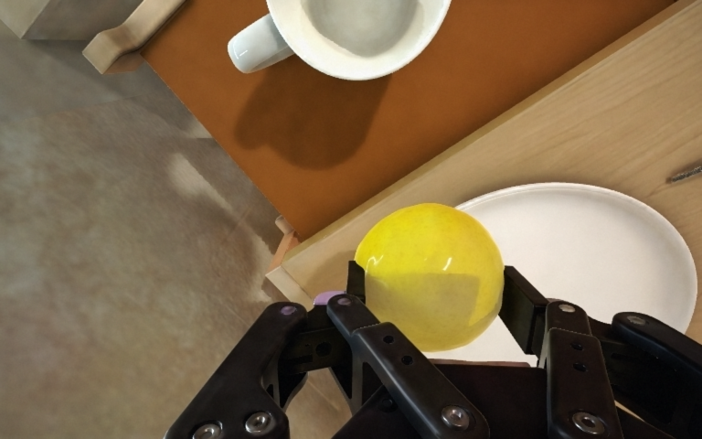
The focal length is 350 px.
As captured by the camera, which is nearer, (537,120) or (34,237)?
(537,120)

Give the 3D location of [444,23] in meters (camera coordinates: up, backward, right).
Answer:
(0.142, -0.255, 0.068)

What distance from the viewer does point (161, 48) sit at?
0.273 metres

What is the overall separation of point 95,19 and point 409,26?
15.56 inches

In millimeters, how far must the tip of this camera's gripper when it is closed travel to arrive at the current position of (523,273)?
161

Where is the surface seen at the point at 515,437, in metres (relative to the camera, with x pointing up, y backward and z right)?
(-0.045, -0.072, 0.034)

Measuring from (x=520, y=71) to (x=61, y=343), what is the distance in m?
0.386

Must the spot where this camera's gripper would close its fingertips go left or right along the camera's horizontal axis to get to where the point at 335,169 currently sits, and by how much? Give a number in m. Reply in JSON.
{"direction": "left", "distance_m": 0.051}

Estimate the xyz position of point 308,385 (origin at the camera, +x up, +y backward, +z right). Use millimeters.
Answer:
(-206, -435, -53)

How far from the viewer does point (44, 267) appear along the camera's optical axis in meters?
0.260

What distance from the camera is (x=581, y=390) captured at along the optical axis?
2.97 inches

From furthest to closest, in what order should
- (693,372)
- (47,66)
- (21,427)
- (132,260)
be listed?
(47,66), (132,260), (21,427), (693,372)

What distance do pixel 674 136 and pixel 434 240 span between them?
22.6 cm

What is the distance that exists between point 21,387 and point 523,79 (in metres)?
0.398

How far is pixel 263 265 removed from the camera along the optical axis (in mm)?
491

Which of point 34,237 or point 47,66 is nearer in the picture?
point 34,237

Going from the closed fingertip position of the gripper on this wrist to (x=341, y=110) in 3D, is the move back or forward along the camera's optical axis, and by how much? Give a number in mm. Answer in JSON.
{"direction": "forward", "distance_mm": 116}

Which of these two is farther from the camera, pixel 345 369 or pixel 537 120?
pixel 537 120

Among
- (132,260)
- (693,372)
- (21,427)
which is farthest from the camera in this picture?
(132,260)

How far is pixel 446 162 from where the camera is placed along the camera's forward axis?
10.21 inches

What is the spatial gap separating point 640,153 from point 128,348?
0.412m

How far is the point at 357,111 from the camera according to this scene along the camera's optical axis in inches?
11.23

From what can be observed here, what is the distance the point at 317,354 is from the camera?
0.381ft

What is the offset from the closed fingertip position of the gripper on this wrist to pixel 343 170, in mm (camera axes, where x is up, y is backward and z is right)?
(71, -139, -44)

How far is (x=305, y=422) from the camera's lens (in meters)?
0.397

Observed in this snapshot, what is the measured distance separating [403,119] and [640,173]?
0.581ft

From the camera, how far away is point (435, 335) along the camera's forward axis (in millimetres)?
146
